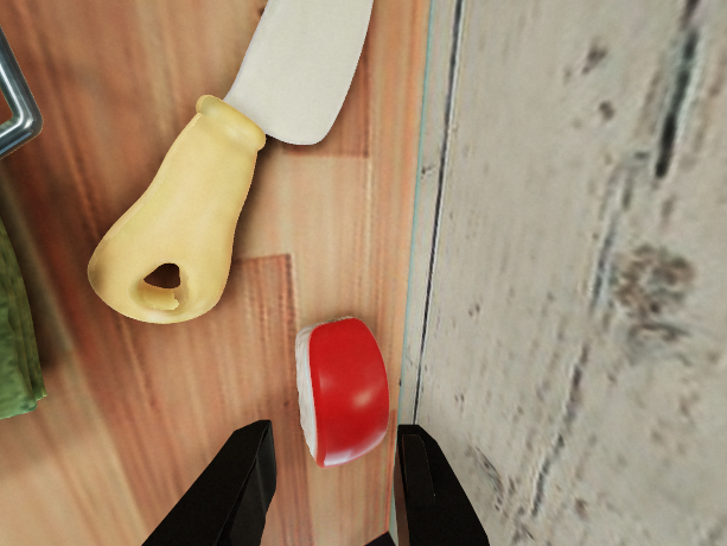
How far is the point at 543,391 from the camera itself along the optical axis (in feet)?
0.244

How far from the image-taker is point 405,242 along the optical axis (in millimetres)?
114

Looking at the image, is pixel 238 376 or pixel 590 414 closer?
pixel 590 414

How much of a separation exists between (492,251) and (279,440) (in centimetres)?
11.0

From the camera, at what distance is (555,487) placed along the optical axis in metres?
0.075

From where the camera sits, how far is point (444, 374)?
4.29 inches

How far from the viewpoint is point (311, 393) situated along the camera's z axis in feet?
0.291

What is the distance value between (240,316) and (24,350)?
47 mm

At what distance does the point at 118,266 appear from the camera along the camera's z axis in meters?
0.060

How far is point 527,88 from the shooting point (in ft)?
0.221

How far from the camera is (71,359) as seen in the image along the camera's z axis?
0.074 metres

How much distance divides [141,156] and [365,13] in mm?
71

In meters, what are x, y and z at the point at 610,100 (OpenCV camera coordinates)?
(0.047, -0.033, 0.055)

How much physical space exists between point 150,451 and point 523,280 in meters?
0.128

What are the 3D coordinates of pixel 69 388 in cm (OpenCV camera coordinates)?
(-8.1, 3.2, 7.6)

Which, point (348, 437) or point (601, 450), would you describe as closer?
point (601, 450)

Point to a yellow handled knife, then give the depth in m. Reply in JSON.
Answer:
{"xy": [312, 33], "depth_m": 0.072}
